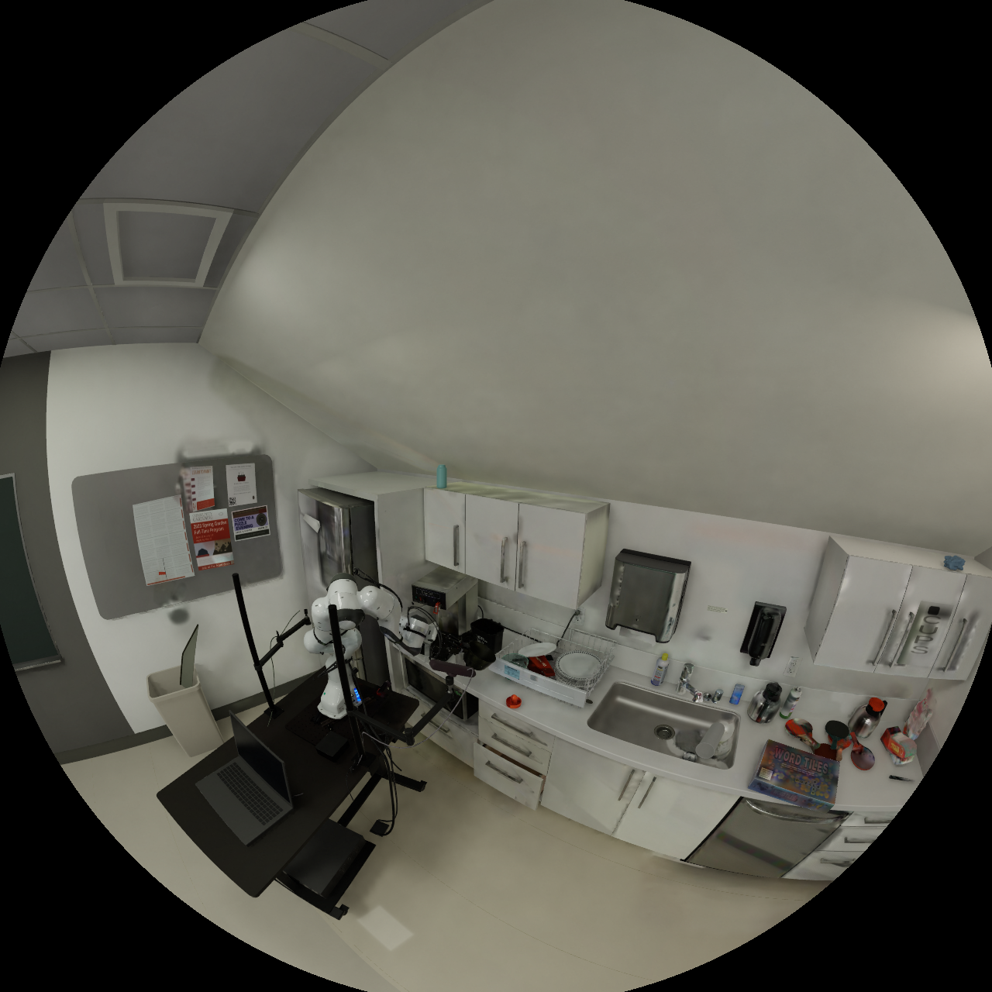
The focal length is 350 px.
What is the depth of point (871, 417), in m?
0.51
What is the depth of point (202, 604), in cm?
177.0
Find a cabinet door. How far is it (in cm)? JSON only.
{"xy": [437, 517], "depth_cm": 202.8}
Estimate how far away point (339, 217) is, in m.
0.61
